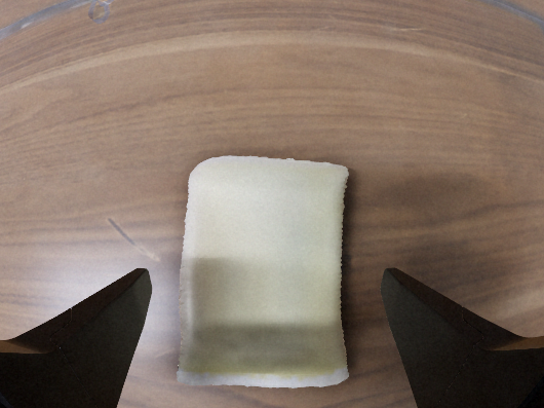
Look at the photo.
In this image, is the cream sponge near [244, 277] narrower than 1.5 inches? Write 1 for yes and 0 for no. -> 0
